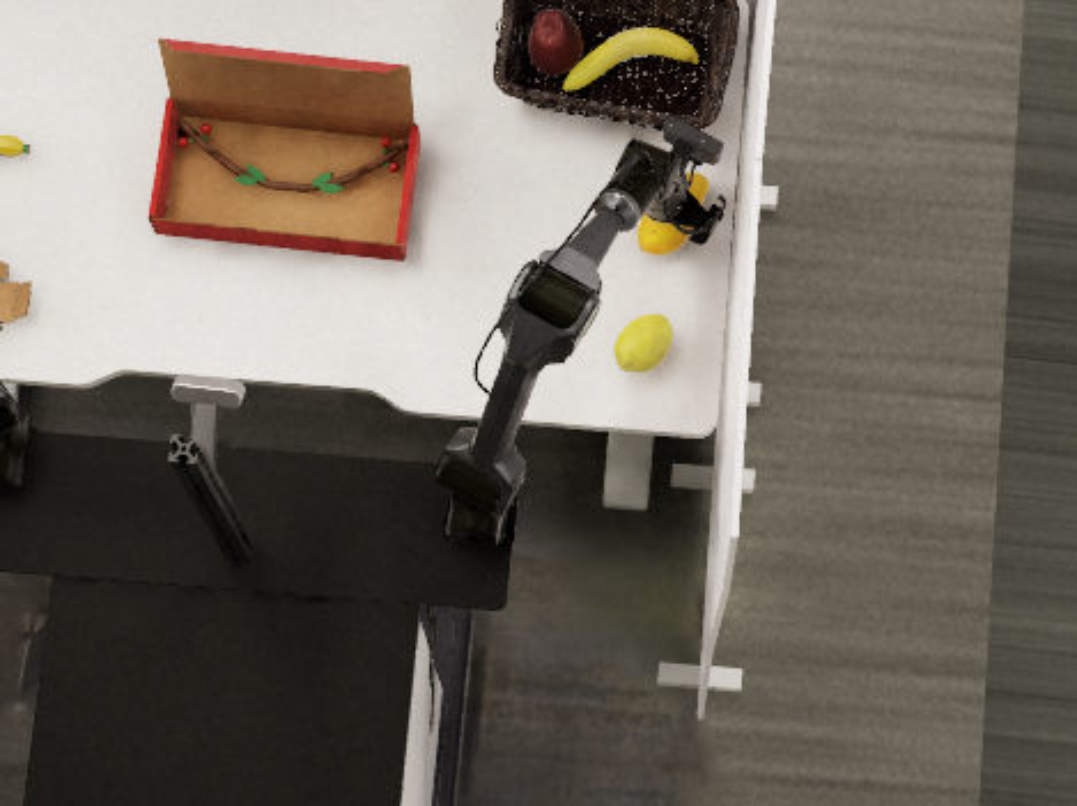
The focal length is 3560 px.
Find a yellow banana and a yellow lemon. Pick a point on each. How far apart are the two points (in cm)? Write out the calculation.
Yellow banana: at (667, 42), depth ≈ 455.7 cm
Yellow lemon: at (639, 338), depth ≈ 443.3 cm
Gap in the image plane ≈ 37.7 cm
Depth gap = 455.7 − 443.3 = 12.4 cm
Distance = √(gap in the image plane² + depth gap²) = √(37.7² + 12.4²) = 39.7 cm
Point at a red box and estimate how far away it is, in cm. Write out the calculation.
Pixel: (210, 86)
Opposite edges: (161, 136), (417, 164)
Apparent span = √((417 − 161)² + (164 − 136)²) = 258 px
True span ≈ 32.5 cm
Depth = focal length × true span / apparent span = 3560 × 32.5 / 258 = 448.4 cm
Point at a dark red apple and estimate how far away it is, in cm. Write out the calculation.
Pixel: (549, 42)
Opposite edges: (555, 9), (555, 75)
Apparent span = 75 − 9 = 66 px
True span ≈ 8.6 cm
Depth = focal length × true span / apparent span = 3560 × 8.6 / 66 = 463.9 cm
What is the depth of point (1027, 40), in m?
5.408
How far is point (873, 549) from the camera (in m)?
5.189
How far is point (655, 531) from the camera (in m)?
5.186
